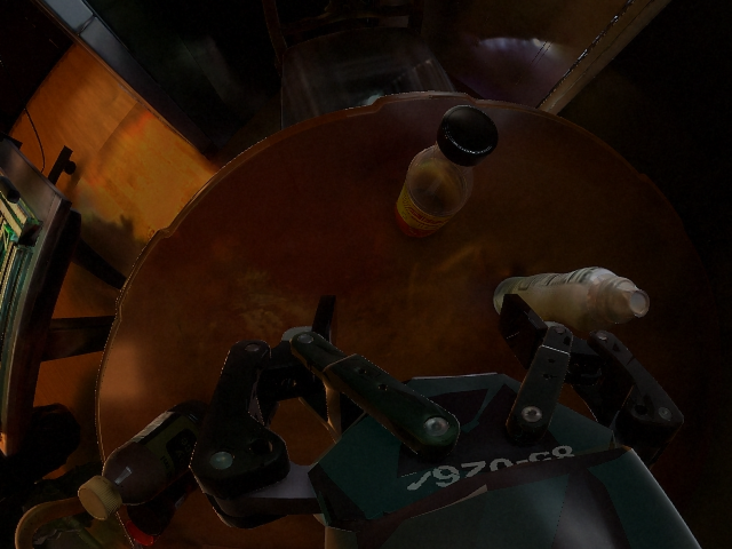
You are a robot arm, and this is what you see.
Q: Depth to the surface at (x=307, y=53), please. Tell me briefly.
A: The camera is 0.701 metres from the surface at (x=307, y=53).
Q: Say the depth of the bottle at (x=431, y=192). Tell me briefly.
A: 0.236 metres, roughly.
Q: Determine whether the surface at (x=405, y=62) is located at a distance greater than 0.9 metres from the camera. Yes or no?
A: No
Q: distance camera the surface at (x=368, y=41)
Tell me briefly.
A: It's roughly 0.706 metres from the lens.
